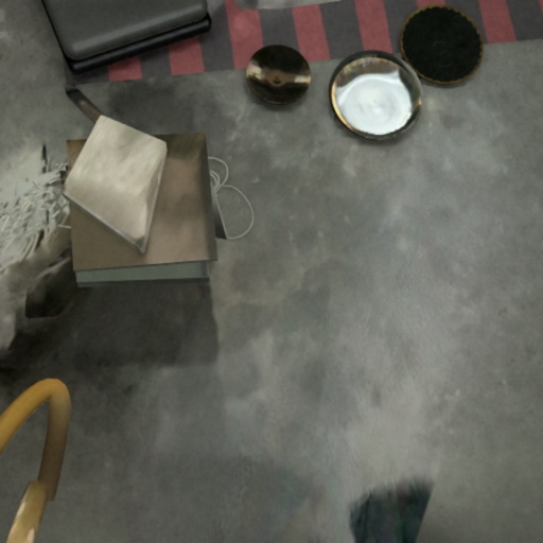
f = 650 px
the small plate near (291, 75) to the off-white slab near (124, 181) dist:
0.77 meters
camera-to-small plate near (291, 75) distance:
2.18 meters
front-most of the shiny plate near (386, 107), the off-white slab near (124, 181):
the off-white slab
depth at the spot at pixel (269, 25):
2.25 meters
